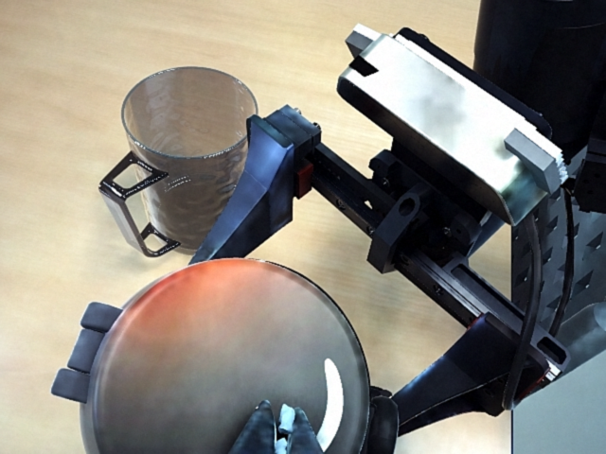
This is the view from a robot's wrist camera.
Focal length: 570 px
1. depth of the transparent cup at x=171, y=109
14.5 inches.
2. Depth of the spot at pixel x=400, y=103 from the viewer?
7.0 inches.
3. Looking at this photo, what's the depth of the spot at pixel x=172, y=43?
20.4 inches.
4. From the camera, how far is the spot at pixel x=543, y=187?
6.7 inches.
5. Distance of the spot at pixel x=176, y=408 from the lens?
4.2 inches.
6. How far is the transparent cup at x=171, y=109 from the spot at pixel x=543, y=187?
10.2 inches.
